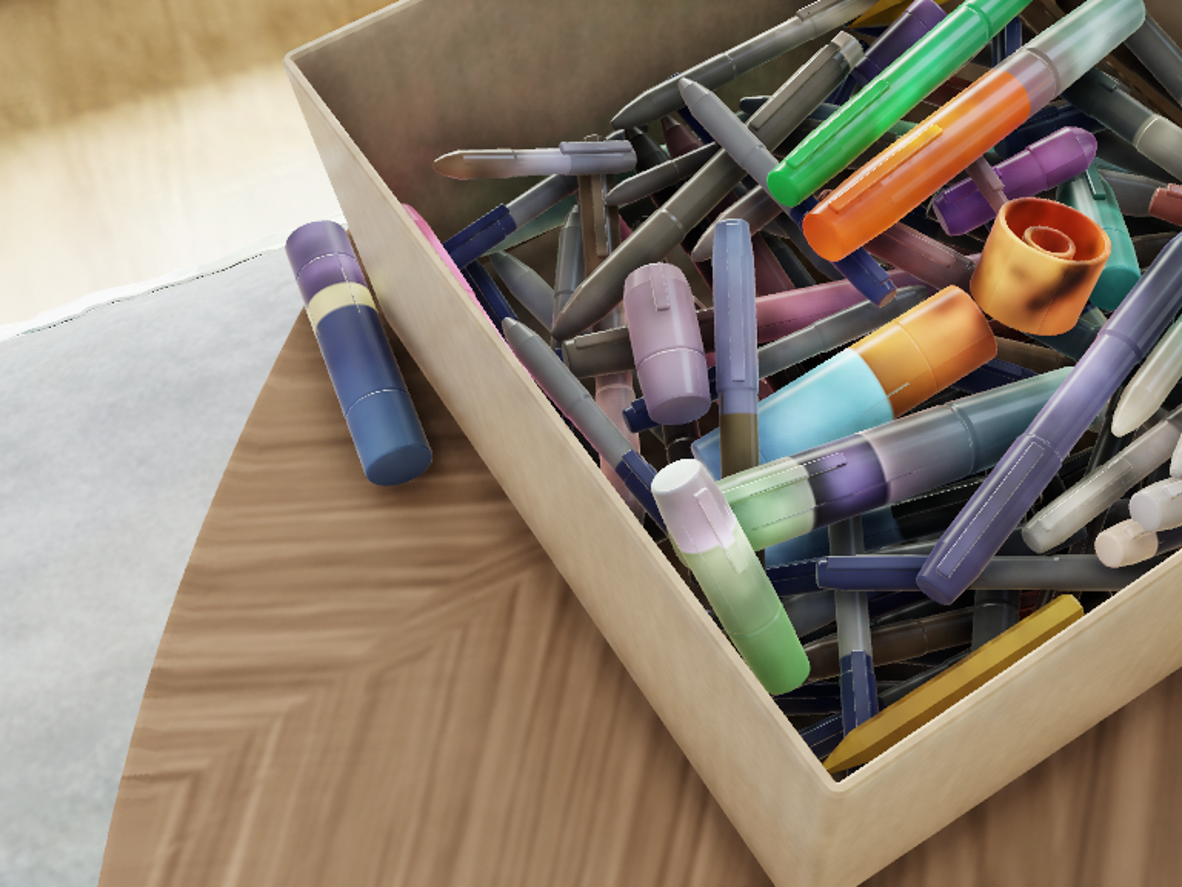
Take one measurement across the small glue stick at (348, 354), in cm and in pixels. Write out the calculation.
Physical size: about 1.8 cm
Edge pixels: (326, 363), (389, 340)
Size in pixels = sqrt((389 - 326)^2 + (363 - 340)^2) = 67 px
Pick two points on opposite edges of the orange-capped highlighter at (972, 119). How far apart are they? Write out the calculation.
Physical size: about 1.5 cm
Edge pixels: (955, 97), (993, 146)
Size in pixels = sqrt((993 - 955)^2 + (146 - 97)^2) = 62 px
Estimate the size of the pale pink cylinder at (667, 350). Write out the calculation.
Physical size: about 3.7 cm
Edge pixels: (651, 265), (682, 423)
Size in pixels = sqrt((682 - 651)^2 + (423 - 265)^2) = 161 px
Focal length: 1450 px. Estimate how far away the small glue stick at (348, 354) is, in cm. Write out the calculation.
Distance = focal length * physical size / size in pixels = 1450 * 1.8 / 67 = 39.0 cm
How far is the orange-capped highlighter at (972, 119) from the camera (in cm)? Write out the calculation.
Distance = focal length * physical size / size in pixels = 1450 * 1.5 / 62 = 35.1 cm
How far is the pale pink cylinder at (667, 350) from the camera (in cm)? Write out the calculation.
Distance = focal length * physical size / size in pixels = 1450 * 3.7 / 161 = 33.3 cm
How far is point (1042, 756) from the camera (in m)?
0.334
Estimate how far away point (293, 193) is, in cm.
164.9
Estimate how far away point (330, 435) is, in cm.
39.0
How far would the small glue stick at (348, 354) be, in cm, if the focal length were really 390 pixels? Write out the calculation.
Distance = focal length * physical size / size in pixels = 390 * 1.8 / 67 = 10.5 cm
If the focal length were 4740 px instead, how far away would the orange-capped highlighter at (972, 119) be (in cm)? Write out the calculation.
Distance = focal length * physical size / size in pixels = 4740 * 1.5 / 62 = 114.7 cm
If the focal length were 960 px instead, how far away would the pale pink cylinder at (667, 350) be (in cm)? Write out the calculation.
Distance = focal length * physical size / size in pixels = 960 * 3.7 / 161 = 22.1 cm
